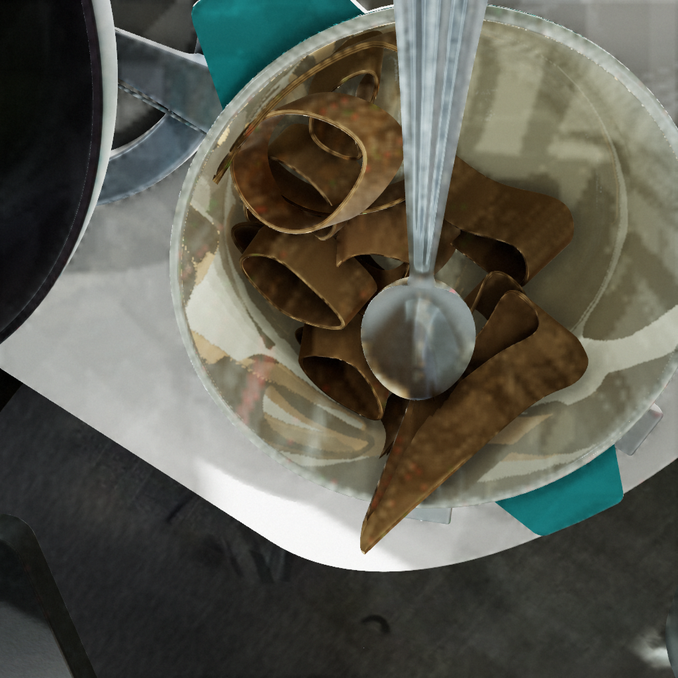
Euclidean distance, fingertips → the brown curled strip at x=535, y=369 (cm)? A rough figure will do. about 13 cm
The gripper must shift which way to line up with the spoon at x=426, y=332, left or right? right
how much further forward from the gripper tips to the spoon
In cm, please. A rough figure will do. about 11 cm
Along the approach direction, how far must the gripper still advance to reach the point at x=673, y=153 (cm)? A rough figure will do. about 9 cm
What is the remaining forward travel for the fingers to reach the point at x=519, y=351 (cm)? A rough figure will do. about 11 cm
